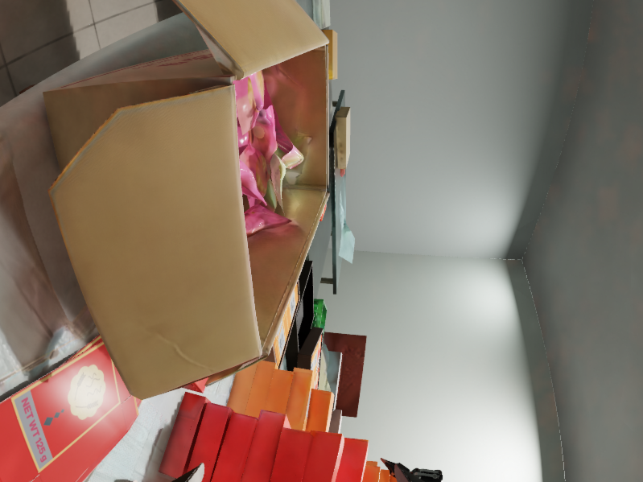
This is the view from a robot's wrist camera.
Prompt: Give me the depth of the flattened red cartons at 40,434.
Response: roughly 251 millimeters

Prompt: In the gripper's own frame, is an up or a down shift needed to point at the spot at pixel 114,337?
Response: up

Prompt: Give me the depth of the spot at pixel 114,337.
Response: roughly 250 millimeters

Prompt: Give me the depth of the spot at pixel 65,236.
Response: roughly 207 millimeters

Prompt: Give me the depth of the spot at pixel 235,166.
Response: roughly 258 millimeters

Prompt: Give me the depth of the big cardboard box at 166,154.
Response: roughly 226 millimeters

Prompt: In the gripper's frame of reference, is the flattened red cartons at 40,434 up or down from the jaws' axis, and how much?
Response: down by 95 millimeters

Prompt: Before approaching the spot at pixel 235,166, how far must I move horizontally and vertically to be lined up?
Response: left by 45 millimeters, then up by 149 millimeters

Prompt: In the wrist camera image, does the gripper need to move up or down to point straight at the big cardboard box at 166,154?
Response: up

